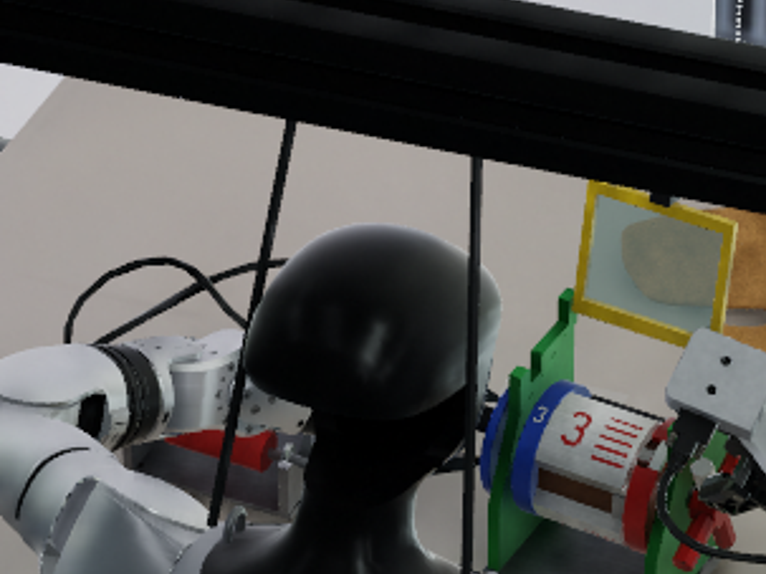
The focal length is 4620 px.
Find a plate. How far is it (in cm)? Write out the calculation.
Pixel: (613, 448)
Endpoints: (546, 427), (649, 461)
Size in pixels = sqrt((649 - 546)^2 + (461 - 427)^2) = 108 px
Actual size: about 6.8 cm
Distance from the camera = focal length * actual size / size in pixels = 4620 * 6.8 / 108 = 290.9 cm
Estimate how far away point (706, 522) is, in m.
2.786
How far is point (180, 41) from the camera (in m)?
1.535
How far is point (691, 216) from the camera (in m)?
2.768
